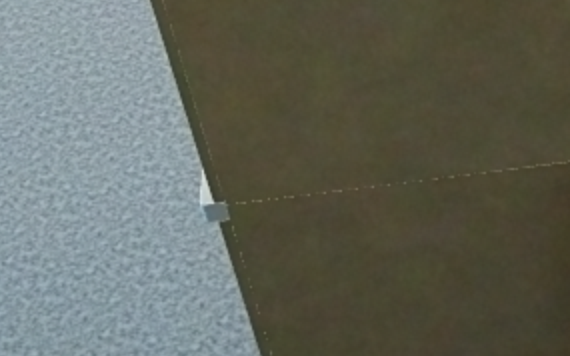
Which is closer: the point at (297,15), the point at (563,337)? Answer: the point at (297,15)
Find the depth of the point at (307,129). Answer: 919 mm
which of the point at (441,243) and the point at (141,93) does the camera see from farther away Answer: the point at (141,93)
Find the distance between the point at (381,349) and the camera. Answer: 1076 mm
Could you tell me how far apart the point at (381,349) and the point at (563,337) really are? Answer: 146 mm
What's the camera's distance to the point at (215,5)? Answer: 850 mm
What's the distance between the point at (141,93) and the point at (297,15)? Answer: 1316 mm
